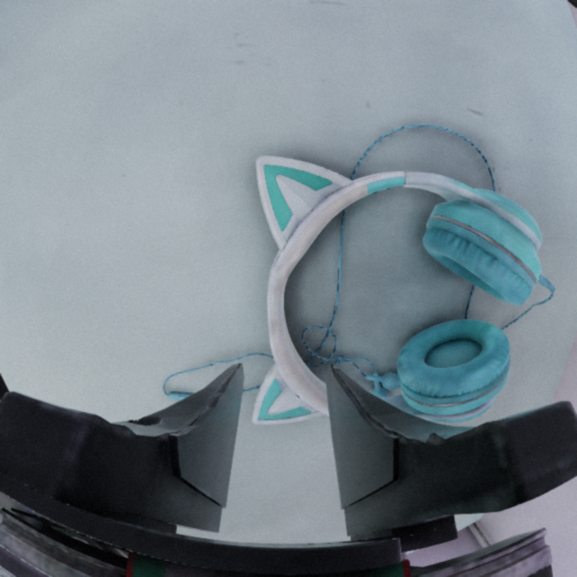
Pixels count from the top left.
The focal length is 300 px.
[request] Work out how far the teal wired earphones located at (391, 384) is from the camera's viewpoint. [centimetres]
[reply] 22.5 centimetres
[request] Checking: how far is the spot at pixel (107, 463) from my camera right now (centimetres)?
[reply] 3.3 centimetres
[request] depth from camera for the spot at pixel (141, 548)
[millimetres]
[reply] 19 millimetres
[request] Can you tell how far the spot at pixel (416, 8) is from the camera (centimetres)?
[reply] 14.3 centimetres
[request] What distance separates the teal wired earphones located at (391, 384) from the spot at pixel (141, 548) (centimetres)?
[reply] 23.5 centimetres
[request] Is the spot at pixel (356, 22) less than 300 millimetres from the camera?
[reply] yes
